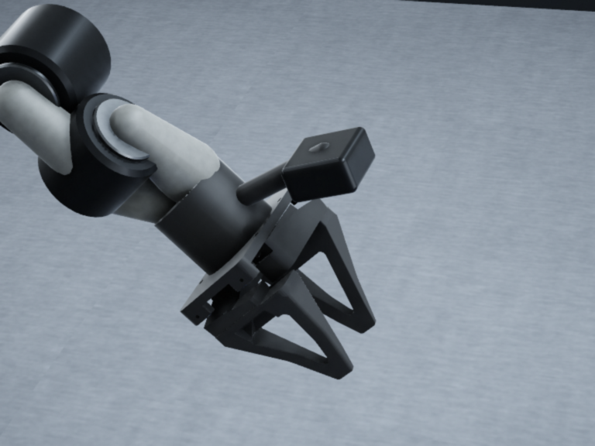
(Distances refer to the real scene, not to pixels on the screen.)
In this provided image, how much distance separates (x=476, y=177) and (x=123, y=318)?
788 mm

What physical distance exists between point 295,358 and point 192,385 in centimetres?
135.1

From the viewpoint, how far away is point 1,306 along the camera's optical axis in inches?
91.92

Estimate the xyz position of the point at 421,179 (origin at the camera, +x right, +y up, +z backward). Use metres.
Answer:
(0.251, 0.089, -2.610)

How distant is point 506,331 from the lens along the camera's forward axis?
2.174 metres

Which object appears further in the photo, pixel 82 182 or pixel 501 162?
pixel 501 162

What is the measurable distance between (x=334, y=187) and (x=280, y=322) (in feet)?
5.033

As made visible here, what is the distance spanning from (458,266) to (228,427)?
0.570 metres

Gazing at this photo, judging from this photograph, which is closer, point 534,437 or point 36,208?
point 534,437

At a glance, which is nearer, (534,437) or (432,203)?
(534,437)

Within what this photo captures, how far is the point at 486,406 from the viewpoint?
6.626ft

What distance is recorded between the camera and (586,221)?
8.009ft

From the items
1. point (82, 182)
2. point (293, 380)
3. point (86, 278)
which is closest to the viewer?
point (82, 182)

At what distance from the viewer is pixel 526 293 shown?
2.262m

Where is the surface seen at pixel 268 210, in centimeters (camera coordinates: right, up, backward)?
(-1.8, 0.8, -77.6)

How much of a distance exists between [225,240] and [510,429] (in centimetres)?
130.3

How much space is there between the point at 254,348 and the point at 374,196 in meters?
1.803

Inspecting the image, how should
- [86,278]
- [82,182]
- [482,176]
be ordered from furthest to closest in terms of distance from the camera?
[482,176]
[86,278]
[82,182]

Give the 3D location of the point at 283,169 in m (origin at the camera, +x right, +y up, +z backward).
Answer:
(-0.008, 0.030, -0.724)

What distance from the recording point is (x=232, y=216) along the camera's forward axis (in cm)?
75.9

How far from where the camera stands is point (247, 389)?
2092 mm

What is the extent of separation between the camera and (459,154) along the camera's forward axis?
268.4cm

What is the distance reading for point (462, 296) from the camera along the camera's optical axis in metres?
2.267
